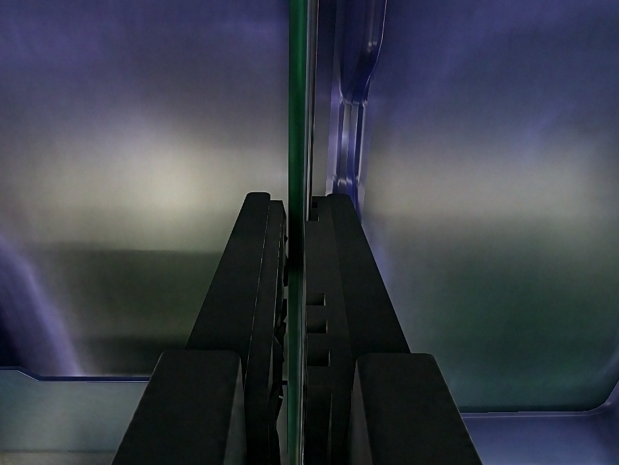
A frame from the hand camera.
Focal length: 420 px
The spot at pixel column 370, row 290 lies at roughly 0.05 meters from the camera.
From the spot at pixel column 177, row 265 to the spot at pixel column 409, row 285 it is 0.06 meters.
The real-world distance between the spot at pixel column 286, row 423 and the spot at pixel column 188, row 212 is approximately 0.05 meters.
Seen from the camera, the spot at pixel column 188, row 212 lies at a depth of 0.10 meters.
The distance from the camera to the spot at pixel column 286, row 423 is 0.09 meters.
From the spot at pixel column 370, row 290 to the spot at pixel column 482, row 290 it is 0.08 meters.
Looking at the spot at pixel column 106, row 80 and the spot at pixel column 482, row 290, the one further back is the spot at pixel column 482, row 290.
